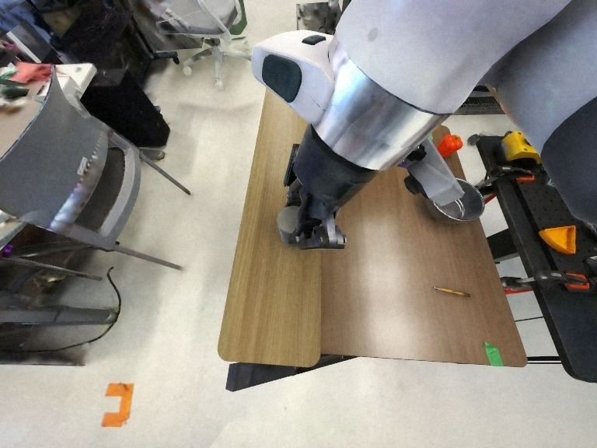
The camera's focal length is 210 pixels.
Give me the depth of the white chair at (214, 25). Use a full sentence.
In camera coordinates, the white chair at (214, 25) has a depth of 1.510 meters.
Report the depth difference of the surface at (54, 159) with respect to the red bell pepper at (455, 145). Use a full sentence.
The additional distance from the camera to the surface at (54, 159), beyond the red bell pepper at (455, 145), is 0.104 meters.
Not the pixel distance, the real one: how far is the white chair at (214, 25) from the surface at (431, 225)? Use a full sentence.
Taking depth into account, the white chair at (214, 25) and the surface at (431, 225) are 2.004 meters apart.
Now find how far the red bell pepper at (455, 145) is from the orange wedge tray at (565, 237). Use a full sentence.
From the orange wedge tray at (565, 237) to the red bell pepper at (455, 145) it is 0.313 meters.
Depth reading at the surface at (244, 356)? Use a full sentence.
Measured from the camera, the surface at (244, 356) is 0.291 meters away.
the orange wedge tray at (565, 237) or the surface at (575, 72) nearer to camera
Use a full sentence.
Of the orange wedge tray at (565, 237) and the surface at (575, 72), the shallower in depth is the surface at (575, 72).
